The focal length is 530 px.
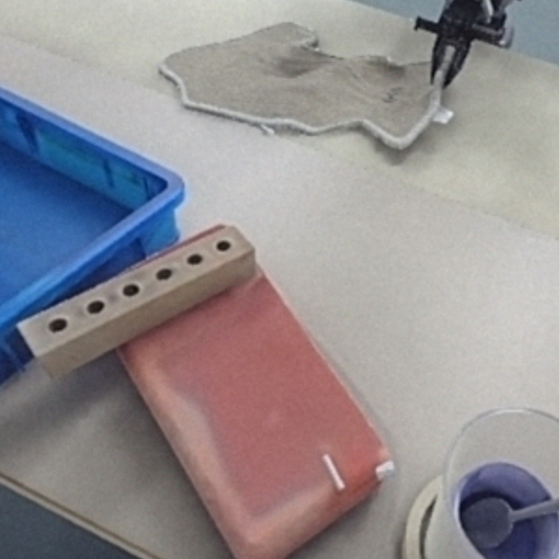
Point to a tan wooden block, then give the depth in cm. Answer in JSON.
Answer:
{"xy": [163, 291], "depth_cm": 39.2}

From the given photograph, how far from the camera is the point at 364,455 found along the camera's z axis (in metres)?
0.335

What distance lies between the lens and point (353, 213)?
1.774 feet

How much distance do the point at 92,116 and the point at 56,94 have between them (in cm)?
6.4

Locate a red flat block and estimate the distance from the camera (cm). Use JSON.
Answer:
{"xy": [215, 358], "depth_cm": 38.7}

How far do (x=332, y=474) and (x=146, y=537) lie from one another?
0.122 metres

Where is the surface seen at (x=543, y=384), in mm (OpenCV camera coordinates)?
(215, 87, 402)

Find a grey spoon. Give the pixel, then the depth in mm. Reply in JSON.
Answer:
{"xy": [489, 520], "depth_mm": 291}

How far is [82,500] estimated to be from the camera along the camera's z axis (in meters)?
0.377

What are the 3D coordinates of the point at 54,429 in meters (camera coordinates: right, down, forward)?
(-0.145, 0.101, 0.410)

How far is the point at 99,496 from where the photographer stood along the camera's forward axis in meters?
0.377

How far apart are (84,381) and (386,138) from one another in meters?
0.385

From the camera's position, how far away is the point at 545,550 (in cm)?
27.5

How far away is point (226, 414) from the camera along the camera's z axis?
0.360 metres

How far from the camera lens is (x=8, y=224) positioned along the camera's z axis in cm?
53.9

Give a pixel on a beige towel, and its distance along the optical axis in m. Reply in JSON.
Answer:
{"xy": [282, 64], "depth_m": 0.703}

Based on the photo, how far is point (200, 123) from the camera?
0.645 m

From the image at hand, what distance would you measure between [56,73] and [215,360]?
499 millimetres

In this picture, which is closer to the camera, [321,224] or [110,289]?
[110,289]

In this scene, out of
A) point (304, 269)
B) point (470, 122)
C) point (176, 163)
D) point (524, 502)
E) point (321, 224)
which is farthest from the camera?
point (470, 122)
